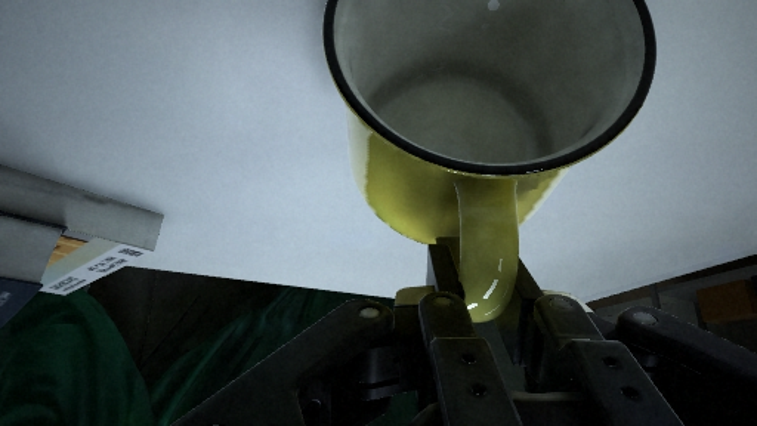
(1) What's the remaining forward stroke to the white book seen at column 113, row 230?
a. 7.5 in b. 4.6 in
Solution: a
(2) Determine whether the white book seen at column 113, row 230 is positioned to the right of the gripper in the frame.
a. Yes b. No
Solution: b
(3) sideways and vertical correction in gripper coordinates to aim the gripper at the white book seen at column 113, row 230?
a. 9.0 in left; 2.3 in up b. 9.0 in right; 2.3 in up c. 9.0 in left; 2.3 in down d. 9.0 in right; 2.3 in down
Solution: c
